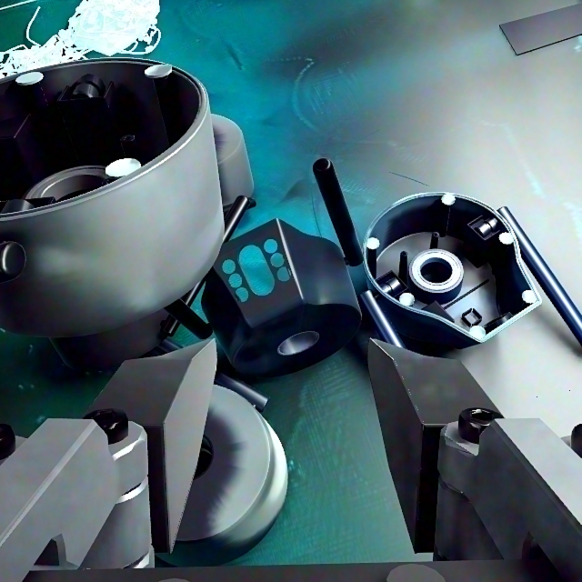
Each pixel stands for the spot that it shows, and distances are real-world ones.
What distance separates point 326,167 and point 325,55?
0.418m

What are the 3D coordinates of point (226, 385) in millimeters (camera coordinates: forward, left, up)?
(498, 51, -75)

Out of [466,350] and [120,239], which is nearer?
[120,239]

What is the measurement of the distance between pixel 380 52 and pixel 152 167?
599mm

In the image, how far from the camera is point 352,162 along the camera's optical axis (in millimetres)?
644

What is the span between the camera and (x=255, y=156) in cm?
66.3

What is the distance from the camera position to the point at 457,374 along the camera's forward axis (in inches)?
4.08

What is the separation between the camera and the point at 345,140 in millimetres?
662

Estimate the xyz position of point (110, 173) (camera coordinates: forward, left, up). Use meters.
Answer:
(0.204, 0.059, 0.038)

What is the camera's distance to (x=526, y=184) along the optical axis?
23.76 inches

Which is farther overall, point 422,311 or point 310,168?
point 310,168

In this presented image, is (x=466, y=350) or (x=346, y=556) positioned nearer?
(x=346, y=556)

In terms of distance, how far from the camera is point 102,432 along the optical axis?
0.227 ft

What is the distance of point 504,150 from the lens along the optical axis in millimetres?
630

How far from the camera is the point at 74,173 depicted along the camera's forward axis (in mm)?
270

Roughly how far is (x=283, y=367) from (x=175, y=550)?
158 millimetres

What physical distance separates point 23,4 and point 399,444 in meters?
0.965
